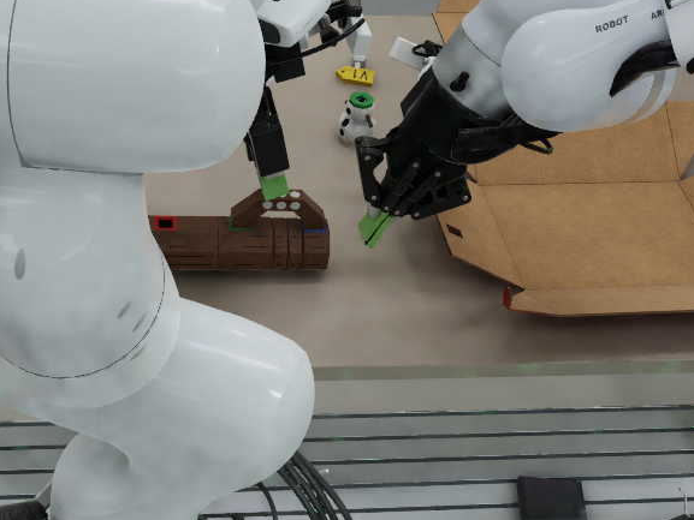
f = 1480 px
- The open box at column 569, row 214 or the point at column 320, row 386: which one is farther away from the camera?
= point at column 320, row 386
- Compared with the snowman at column 359, row 113, is the point at column 318, row 514 farther from the camera? Return a boolean.
= false
- What distance separates the brown toy at column 245, row 207 from the camera (centimetres)?
= 137
- What's the depth of the point at column 573, row 479 in this frame (centimetres)?
= 148
- depth of the log at column 291, row 246 relative to the point at column 279, row 37, how much more
(Unit: centimetres)
= 21
